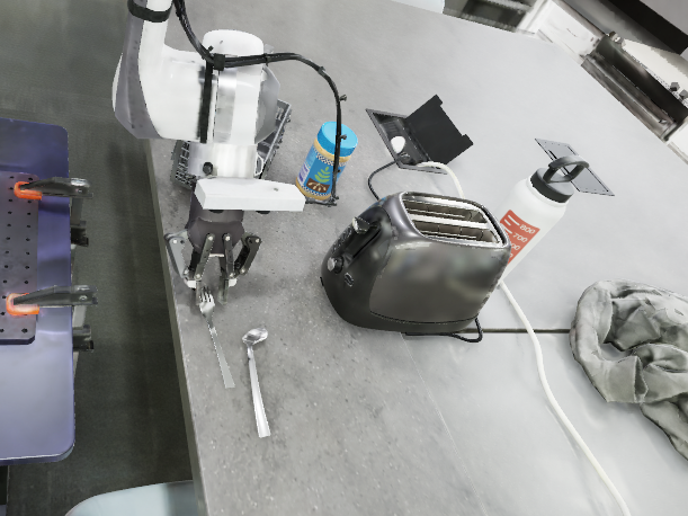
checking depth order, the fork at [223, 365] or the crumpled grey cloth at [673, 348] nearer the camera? The fork
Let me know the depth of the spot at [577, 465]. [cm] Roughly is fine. 91 centimetres
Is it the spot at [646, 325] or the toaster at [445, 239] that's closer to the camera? The toaster at [445, 239]
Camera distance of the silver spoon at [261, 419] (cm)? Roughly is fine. 71 centimetres
